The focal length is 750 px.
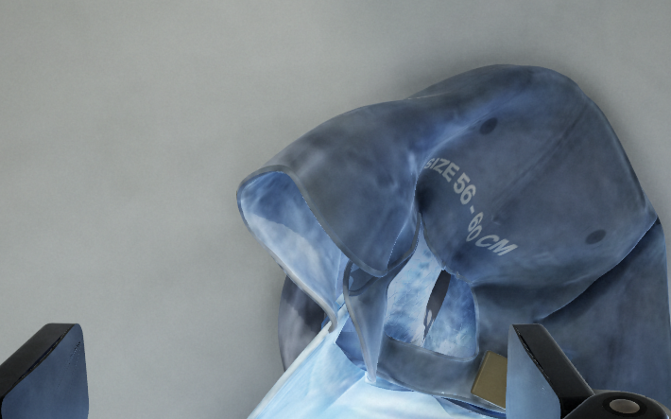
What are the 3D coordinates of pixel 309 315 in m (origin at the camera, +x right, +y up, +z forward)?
(-0.010, -0.041, 0.287)

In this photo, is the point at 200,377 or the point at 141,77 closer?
the point at 141,77

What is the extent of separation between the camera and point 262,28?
0.285 meters

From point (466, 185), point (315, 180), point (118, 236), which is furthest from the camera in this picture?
point (118, 236)

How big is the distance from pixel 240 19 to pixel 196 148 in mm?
53

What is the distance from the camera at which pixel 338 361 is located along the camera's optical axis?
0.279 metres

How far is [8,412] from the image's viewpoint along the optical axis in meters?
0.117

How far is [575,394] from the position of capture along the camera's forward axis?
11.6 cm

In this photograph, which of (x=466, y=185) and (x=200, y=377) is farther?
(x=200, y=377)

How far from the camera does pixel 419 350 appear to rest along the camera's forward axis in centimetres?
30.4

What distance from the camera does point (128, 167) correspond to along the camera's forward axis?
29.1cm

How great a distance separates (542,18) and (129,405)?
237 millimetres

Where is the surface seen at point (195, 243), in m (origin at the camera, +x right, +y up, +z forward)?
(-0.057, -0.014, 0.305)

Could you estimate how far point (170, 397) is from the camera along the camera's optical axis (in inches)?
12.71

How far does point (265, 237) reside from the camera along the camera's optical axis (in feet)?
0.802

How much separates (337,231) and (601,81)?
6.51 inches

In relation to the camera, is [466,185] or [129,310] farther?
[129,310]

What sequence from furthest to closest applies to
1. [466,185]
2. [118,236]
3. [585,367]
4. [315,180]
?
[585,367], [118,236], [466,185], [315,180]

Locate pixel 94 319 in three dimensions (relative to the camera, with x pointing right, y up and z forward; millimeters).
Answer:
(-99, -45, 307)

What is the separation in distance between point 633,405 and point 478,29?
0.219 m

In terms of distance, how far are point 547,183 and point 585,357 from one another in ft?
0.269

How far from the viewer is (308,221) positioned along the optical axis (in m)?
0.253

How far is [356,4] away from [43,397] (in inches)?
7.93
